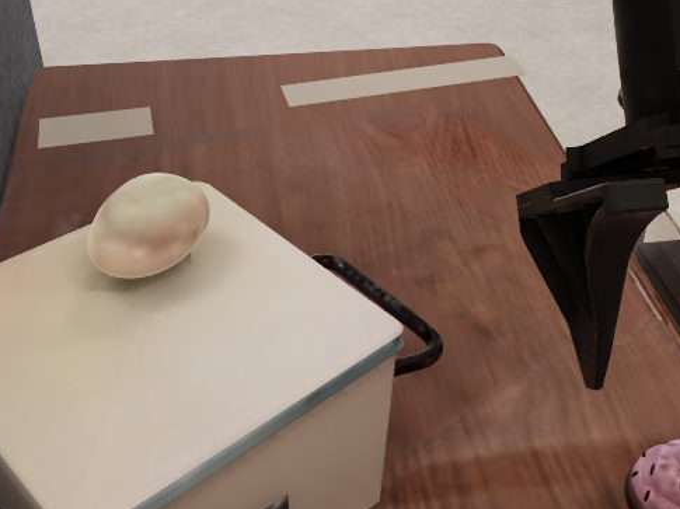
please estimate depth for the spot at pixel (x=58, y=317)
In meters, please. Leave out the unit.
0.375
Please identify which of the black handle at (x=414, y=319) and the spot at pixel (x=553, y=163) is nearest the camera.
black handle at (x=414, y=319)
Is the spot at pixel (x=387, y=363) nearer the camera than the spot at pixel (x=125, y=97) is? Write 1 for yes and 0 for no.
1
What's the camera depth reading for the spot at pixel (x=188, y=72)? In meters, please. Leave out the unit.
0.768
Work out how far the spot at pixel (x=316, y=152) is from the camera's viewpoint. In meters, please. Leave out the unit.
0.668
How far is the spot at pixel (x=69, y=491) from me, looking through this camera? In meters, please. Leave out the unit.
0.307
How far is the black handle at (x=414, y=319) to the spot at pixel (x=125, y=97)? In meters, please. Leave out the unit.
0.373
